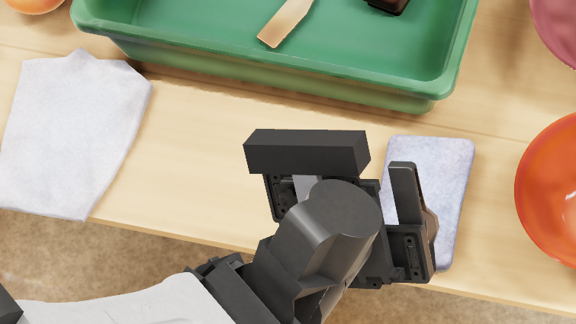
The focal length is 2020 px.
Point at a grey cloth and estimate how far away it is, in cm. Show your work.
Position in the image: (53, 120)
Edges: (7, 119), (128, 150)
Span in pixels = sqrt((128 - 7)^2 + (150 - 119)^2) = 125 px
Real span: about 11.3 cm
Depth = focal length * real span / span in pixels = 2020 * 11.3 / 125 = 182.6 cm
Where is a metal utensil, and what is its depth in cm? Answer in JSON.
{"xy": [287, 19], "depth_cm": 176.4}
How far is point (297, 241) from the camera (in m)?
1.42
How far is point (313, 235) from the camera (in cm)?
141.5
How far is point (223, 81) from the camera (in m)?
1.76
